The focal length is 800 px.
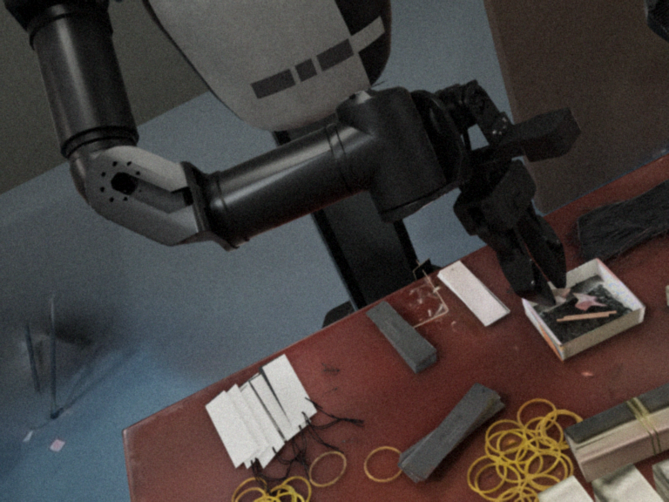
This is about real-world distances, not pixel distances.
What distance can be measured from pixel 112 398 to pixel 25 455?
287 mm

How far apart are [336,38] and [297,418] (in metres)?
0.471

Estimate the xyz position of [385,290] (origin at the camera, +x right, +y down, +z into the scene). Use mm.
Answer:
(97, 75, 1523)

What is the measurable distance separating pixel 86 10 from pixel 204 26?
0.425ft

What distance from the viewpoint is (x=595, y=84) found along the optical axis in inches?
82.48

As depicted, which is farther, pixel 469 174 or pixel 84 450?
pixel 84 450

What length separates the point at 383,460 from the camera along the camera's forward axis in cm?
92.0

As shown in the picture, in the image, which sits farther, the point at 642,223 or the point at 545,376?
the point at 642,223

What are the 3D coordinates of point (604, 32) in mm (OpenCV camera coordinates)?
(680, -550, 2019)

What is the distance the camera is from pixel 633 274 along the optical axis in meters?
0.994

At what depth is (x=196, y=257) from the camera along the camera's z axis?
2.752 m

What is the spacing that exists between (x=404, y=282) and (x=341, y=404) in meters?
0.554

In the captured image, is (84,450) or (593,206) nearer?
(593,206)

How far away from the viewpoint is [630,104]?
216.4 centimetres

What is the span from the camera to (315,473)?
940 millimetres

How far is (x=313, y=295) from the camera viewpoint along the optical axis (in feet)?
7.835

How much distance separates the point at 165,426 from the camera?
1085 millimetres
